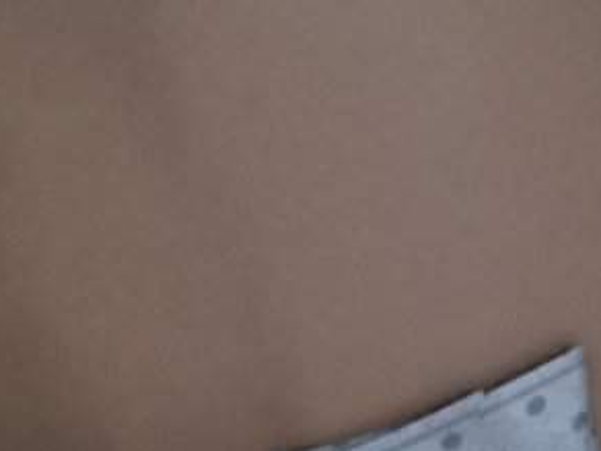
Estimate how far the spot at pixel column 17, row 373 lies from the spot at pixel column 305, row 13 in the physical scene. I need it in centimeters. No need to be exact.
17 cm
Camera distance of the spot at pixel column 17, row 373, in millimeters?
183 mm
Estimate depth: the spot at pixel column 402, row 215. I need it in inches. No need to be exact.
8 in
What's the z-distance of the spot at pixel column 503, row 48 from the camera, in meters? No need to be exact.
0.19 m
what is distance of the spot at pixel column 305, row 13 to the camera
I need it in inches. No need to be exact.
7 in
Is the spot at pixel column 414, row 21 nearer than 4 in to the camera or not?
no
